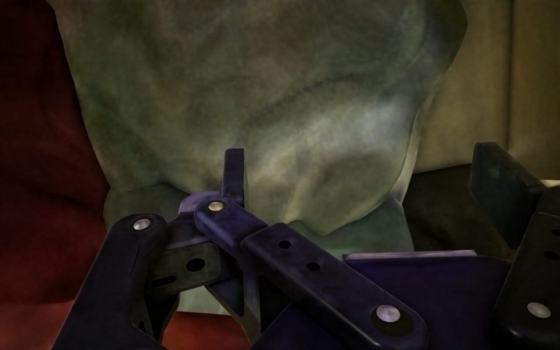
How far from the tips of my gripper is the spot at pixel (x=556, y=33) (inches)? Number only.
5.8
How far from the tips of my gripper is the spot at pixel (x=14, y=49) (inches)? Number only.
8.5
How far from the tips of my gripper is the spot at pixel (x=420, y=231) (inches)? Number only.
7.7
